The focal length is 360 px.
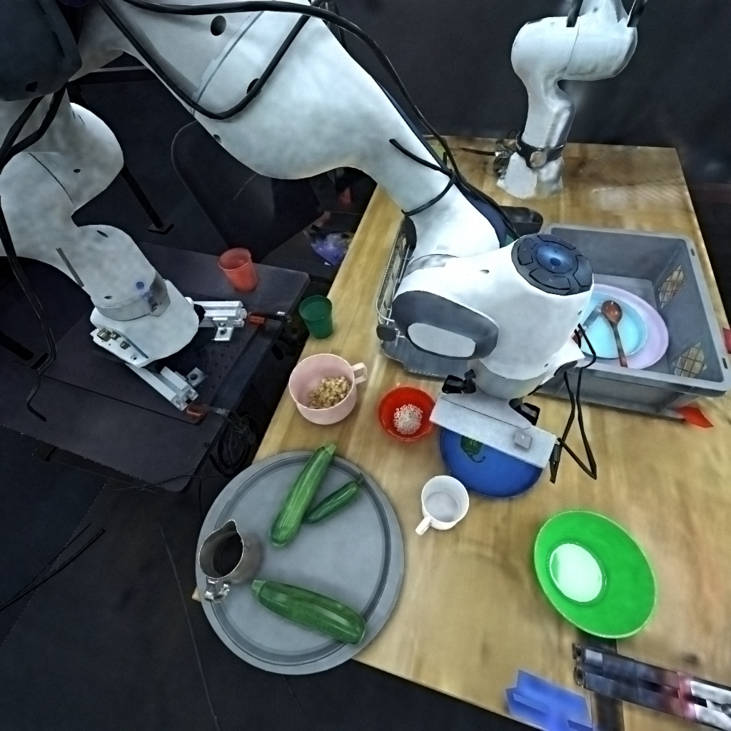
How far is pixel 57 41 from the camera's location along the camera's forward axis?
0.733 ft

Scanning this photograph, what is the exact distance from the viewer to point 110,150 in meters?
0.514

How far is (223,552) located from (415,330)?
525 millimetres

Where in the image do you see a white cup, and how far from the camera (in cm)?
(440, 510), 62.7 cm

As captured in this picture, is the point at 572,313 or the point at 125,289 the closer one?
the point at 572,313

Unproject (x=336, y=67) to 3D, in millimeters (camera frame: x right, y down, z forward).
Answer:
(-20, -203, 246)

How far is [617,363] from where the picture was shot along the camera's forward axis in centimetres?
75.1

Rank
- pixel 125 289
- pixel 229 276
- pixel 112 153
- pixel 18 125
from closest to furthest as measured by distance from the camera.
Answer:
pixel 18 125
pixel 112 153
pixel 125 289
pixel 229 276

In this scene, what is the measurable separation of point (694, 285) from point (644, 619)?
0.615 meters

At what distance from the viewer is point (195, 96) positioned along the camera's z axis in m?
0.237

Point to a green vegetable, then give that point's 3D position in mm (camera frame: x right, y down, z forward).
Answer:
(318,514), at (-81, 254, 618)

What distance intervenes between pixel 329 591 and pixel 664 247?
3.197ft

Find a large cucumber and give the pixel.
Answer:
(344, 627)

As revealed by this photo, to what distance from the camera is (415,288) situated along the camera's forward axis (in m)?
0.347

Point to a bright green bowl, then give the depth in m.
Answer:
[602,561], 0.563 m

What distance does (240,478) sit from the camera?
67.9 cm

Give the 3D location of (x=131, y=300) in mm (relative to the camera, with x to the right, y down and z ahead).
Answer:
(-401, -111, 621)

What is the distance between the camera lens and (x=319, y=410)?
658 millimetres

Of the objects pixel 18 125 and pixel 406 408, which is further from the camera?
pixel 406 408

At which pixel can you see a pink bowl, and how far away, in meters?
(310, 379), 0.775 meters

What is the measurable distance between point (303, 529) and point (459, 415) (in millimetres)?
377

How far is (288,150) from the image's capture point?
0.256 metres

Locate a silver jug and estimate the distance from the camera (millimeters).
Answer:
[230, 553], 616 millimeters
